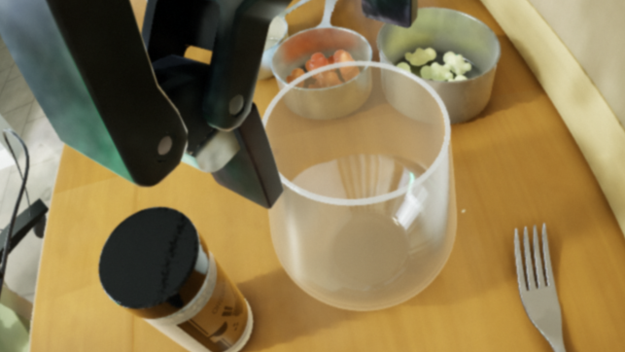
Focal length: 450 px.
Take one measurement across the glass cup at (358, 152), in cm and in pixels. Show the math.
True size ≈ 10.6 cm
Edge pixels: (352, 61), (369, 310)
Size in the image = sqrt((369 - 352)^2 + (310 - 61)^2) = 250 px
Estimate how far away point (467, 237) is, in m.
0.245
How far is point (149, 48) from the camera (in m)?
0.090
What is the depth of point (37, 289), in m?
0.285
